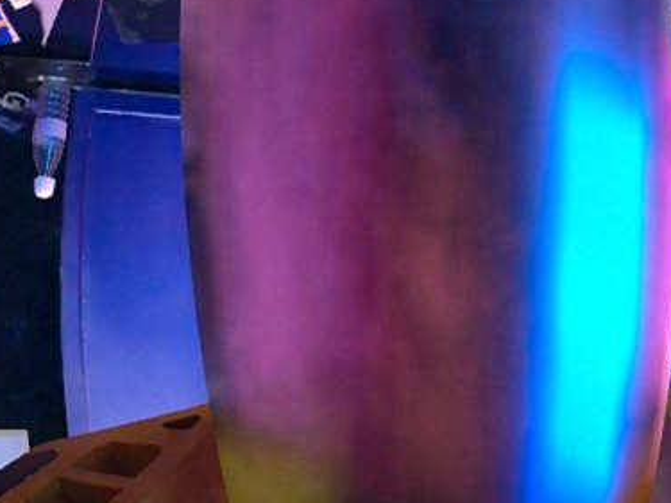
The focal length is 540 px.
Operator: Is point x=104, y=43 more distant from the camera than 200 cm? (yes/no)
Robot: no
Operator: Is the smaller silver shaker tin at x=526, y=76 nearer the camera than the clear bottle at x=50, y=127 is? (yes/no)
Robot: yes
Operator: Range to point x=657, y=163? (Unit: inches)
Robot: That's 2.0 in.
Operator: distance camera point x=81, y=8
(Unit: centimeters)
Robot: Point x=81, y=8 sits about 109.8 cm away.
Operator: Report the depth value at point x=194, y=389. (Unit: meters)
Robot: The depth is 1.272 m.
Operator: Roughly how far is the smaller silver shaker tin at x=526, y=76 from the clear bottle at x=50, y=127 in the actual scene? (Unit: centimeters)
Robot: Just about 130.0 cm.
